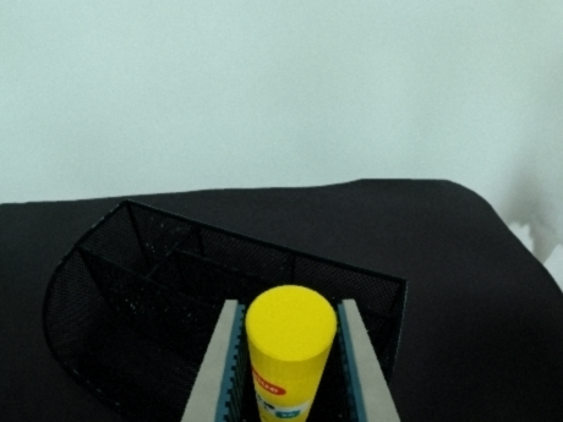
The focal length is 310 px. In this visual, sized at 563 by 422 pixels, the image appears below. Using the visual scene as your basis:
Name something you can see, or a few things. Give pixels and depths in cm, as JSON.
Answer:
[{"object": "yellow glue stick", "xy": [274, 336], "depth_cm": 9.4}, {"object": "black mesh pen holder", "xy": [197, 305], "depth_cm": 16.3}]

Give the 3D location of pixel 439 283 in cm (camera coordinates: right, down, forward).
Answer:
(16.9, 7.7, 29.9)

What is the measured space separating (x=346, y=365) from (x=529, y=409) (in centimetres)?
25.2

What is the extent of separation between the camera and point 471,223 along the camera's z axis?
0.38m

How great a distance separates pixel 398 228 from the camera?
372mm

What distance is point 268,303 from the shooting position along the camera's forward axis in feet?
0.34

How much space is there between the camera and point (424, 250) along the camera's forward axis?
13.39 inches

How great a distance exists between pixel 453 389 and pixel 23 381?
37.9 cm

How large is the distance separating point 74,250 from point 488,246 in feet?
1.46

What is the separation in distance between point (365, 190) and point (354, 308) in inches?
14.05

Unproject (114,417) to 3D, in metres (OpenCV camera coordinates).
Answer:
(-0.131, 0.159, 0.182)

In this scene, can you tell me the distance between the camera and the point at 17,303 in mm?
254

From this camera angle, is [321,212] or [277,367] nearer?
[277,367]

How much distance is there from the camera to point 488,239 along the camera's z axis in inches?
13.96

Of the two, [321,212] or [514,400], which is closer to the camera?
[514,400]

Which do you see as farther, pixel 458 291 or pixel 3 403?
pixel 458 291

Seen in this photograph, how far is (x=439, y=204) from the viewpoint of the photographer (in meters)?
0.41

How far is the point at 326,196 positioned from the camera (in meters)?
0.42
